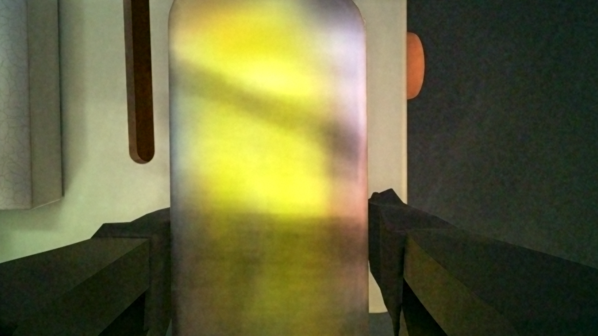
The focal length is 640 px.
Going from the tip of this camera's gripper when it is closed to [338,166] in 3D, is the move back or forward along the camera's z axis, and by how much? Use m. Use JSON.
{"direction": "back", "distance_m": 0.024}

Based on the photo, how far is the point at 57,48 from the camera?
0.575 ft

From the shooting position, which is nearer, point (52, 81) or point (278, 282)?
point (278, 282)

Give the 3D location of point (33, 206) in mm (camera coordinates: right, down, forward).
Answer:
(-66, 10, 160)

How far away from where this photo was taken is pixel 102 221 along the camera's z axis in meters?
0.182

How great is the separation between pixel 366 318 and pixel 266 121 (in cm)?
4.2

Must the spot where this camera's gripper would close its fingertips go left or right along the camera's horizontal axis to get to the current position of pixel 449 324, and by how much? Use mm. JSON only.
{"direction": "right", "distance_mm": 25}

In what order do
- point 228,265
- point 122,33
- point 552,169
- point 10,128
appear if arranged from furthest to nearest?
point 552,169 > point 122,33 > point 10,128 > point 228,265

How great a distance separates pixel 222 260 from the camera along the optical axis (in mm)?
120

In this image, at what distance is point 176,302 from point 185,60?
0.045 m

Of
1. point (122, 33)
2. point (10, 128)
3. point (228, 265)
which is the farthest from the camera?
point (122, 33)

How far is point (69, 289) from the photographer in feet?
0.269

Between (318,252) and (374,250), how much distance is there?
0.017 m

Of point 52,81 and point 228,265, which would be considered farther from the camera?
point 52,81

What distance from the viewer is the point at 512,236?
294 millimetres

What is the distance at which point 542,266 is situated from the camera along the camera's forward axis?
0.290 ft

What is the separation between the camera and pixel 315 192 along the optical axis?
11.9 cm

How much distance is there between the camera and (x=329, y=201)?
4.68 inches

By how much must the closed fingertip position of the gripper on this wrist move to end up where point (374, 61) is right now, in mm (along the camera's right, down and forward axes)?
(26, -40, 36)

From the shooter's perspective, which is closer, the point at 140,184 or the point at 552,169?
the point at 140,184

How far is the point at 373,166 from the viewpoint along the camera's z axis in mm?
181

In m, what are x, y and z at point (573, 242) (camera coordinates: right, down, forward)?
(0.126, 0.034, 0.294)

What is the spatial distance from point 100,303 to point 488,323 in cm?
5.4

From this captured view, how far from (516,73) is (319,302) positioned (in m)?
0.204

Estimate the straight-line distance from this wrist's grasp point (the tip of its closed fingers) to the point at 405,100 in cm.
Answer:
5.9

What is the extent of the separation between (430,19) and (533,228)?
10.6 centimetres

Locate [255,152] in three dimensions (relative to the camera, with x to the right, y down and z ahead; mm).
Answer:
(-8, -3, 119)
